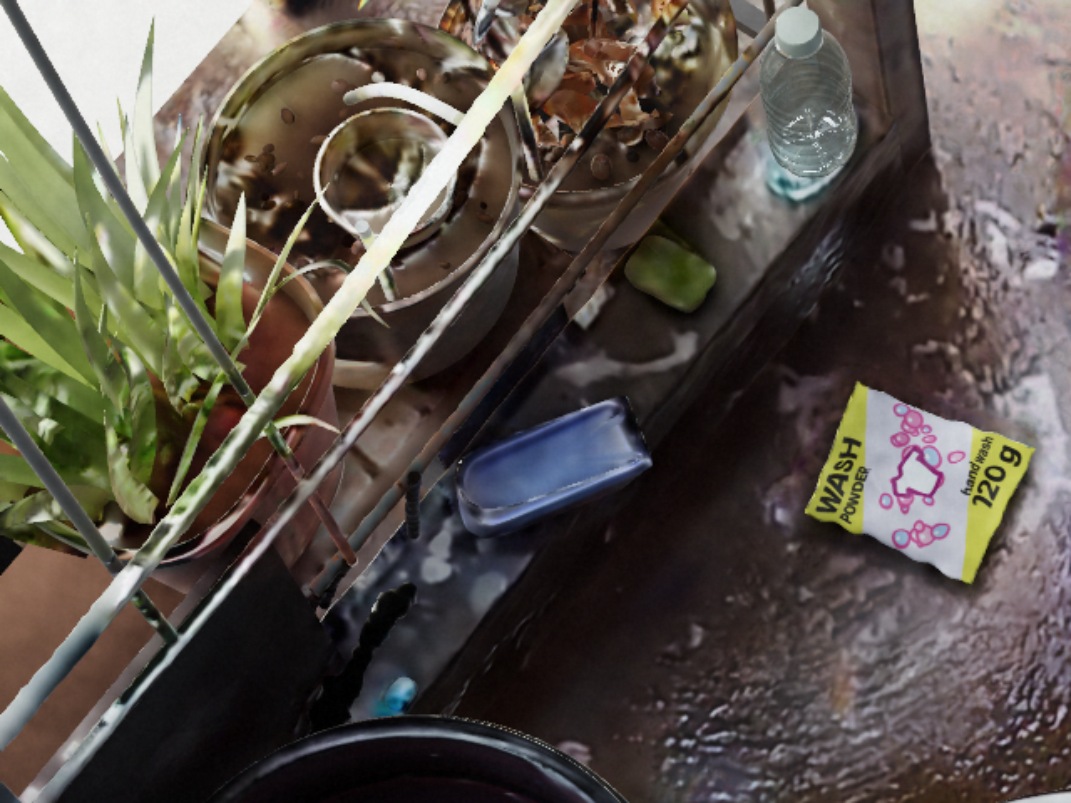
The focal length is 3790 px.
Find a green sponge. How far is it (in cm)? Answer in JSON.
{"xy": [651, 271], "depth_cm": 256.0}
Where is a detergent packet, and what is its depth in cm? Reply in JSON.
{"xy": [871, 484], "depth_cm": 258.9}
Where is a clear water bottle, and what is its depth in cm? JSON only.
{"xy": [812, 97], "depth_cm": 246.9}
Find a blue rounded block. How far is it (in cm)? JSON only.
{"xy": [506, 501], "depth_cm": 249.8}
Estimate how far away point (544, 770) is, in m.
2.243
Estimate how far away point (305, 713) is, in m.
2.469
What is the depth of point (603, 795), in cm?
222.7
